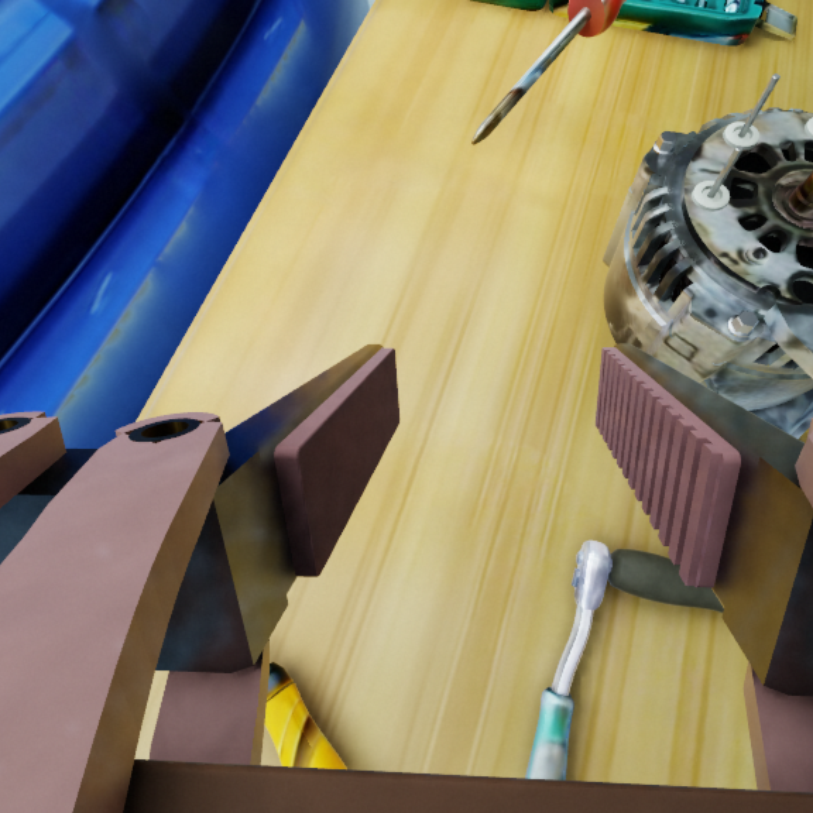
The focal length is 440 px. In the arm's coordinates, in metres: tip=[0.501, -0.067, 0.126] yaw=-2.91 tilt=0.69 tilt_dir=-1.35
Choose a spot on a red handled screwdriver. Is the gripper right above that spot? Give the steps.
Red handled screwdriver: at (597, 11)
Spot straight below the gripper: (491, 496)
Gap right in the image ≈ 0.042 m
Gap up in the image ≈ 0.173 m
Image right, in the arm's axes = (cos(yaw), sin(yaw)) = (cos(-2.91), sin(-2.91)) = (-0.973, -0.230)
Image up, in the arm's axes = (-sin(yaw), cos(yaw)) = (0.230, -0.973)
Move = gap right · image right + gap up · image up = 0.042 · (-0.973, -0.230) + 0.173 · (0.230, -0.973) = (-0.001, -0.178) m
Goal = tip + move = (0.501, -0.067) + (-0.001, -0.178) = (0.500, -0.245) m
Distance to move = √((-0.001)² + (-0.178)²) = 0.178 m
Lined up (within 0.02 m)? 0.178 ≥ 0.02, so no
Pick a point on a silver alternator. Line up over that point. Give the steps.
Silver alternator: at (762, 232)
Spot straight below the gripper: (491, 496)
Gap right in the image ≈ 0.118 m
Gap up in the image ≈ 0.098 m
Image right, in the arm's axes = (cos(yaw), sin(yaw)) = (cos(-2.91), sin(-2.91)) = (-0.973, -0.230)
Image up, in the arm's axes = (-sin(yaw), cos(yaw)) = (0.230, -0.973)
Move = gap right · image right + gap up · image up = 0.118 · (-0.973, -0.230) + 0.098 · (0.230, -0.973) = (-0.092, -0.122) m
Goal = tip + move = (0.501, -0.067) + (-0.092, -0.122) = (0.409, -0.189) m
Distance to move = √((-0.092)² + (-0.122)²) = 0.153 m
Already lined up (within 0.02 m)? 0.153 ≥ 0.02, so no
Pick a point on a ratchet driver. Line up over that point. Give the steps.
Ratchet driver: at (548, 747)
Spot straight below the gripper: (491, 496)
Gap right in the image ≈ 0.030 m
Gap up in the image ≈ -0.130 m
Image right, in the arm's axes = (cos(yaw), sin(yaw)) = (cos(-2.91), sin(-2.91)) = (-0.973, -0.230)
Image up, in the arm's axes = (-sin(yaw), cos(yaw)) = (0.230, -0.973)
Move = gap right · image right + gap up · image up = 0.030 · (-0.973, -0.230) + (-0.130) · (0.230, -0.973) = (-0.059, 0.120) m
Goal = tip + move = (0.501, -0.067) + (-0.059, 0.120) = (0.442, 0.053) m
Distance to move = √((-0.059)² + 0.120²) = 0.134 m
Already lined up (within 0.02 m)? 0.134 ≥ 0.02, so no
